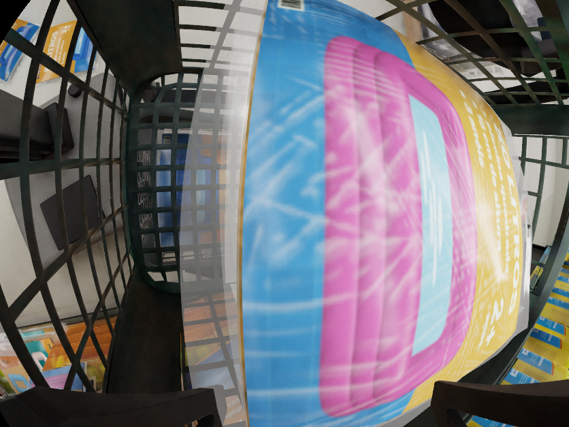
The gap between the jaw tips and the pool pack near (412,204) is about 3.5 in.
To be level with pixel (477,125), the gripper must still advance 1.9 in.
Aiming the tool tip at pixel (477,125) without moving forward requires 4.3 in right and 5.9 in up.
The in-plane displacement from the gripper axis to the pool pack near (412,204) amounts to 1.3 in right and 3.2 in up.
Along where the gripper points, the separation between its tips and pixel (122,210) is 3.8 in.
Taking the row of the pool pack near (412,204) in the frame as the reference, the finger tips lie below it.
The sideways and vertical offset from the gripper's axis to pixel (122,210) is 7.4 in left and 3.8 in up.
